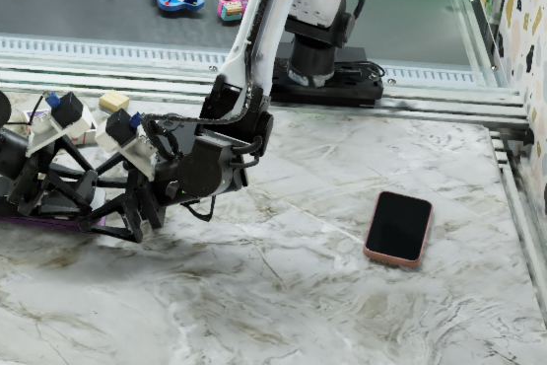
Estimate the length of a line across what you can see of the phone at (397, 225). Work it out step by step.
Physical size ≈ 7.1 cm
Edge pixels: (372, 219), (425, 232)
Size in the image = √((425 - 372)² + (232 - 219)²) = 55 px
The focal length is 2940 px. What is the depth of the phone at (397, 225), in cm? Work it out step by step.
Distance = focal length · physical size / size in the image = 2940 · 7.1 / 55 = 379.5 cm
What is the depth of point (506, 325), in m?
3.680
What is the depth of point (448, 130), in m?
4.053
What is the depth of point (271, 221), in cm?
380.6
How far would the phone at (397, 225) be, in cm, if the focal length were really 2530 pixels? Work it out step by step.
Distance = focal length · physical size / size in the image = 2530 · 7.1 / 55 = 326.6 cm
